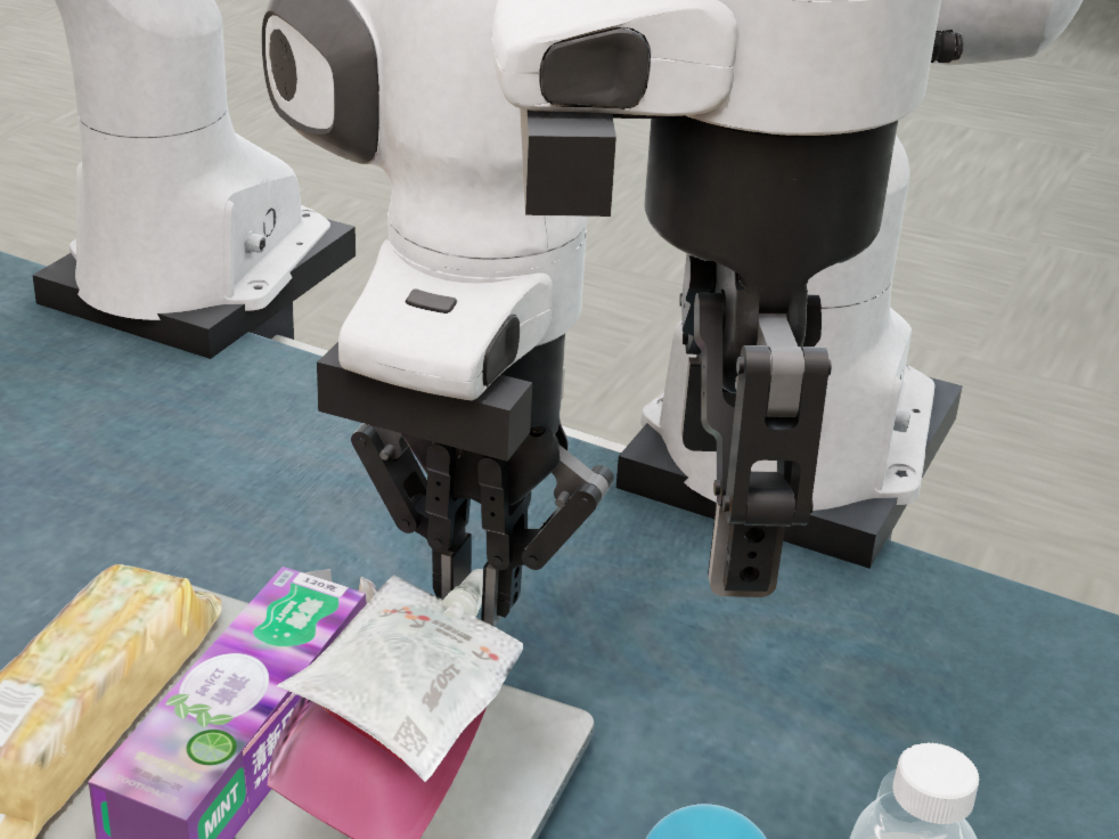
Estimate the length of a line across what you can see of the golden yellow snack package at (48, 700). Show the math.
Physical size ≈ 6.8 cm
Edge pixels: (7, 665), (108, 751)
Size in pixels = sqrt((108 - 7)^2 + (751 - 665)^2) = 133 px
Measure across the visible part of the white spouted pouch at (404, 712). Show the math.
Physical size ≈ 8.3 cm
Edge pixels: (314, 662), (469, 748)
Size in pixels = sqrt((469 - 314)^2 + (748 - 662)^2) = 177 px
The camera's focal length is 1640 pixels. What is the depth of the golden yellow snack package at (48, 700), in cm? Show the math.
Depth = focal length * physical size / size in pixels = 1640 * 6.8 / 133 = 83.8 cm
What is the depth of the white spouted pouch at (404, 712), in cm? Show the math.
Depth = focal length * physical size / size in pixels = 1640 * 8.3 / 177 = 76.9 cm
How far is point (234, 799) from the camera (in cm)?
78.9
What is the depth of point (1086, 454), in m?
2.458
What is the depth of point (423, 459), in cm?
79.3
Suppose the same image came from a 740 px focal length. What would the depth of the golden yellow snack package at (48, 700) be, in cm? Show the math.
Depth = focal length * physical size / size in pixels = 740 * 6.8 / 133 = 37.8 cm
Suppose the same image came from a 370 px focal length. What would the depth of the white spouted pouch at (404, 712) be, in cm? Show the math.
Depth = focal length * physical size / size in pixels = 370 * 8.3 / 177 = 17.4 cm
